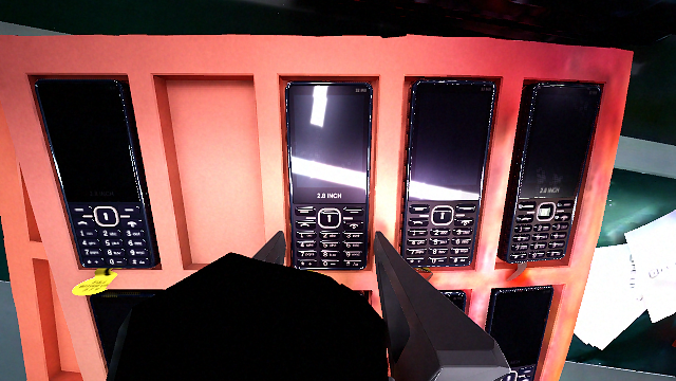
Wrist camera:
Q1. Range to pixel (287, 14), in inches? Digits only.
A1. 9.4

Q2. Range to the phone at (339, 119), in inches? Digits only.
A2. 5.2

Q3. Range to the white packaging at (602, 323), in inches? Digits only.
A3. 11.9

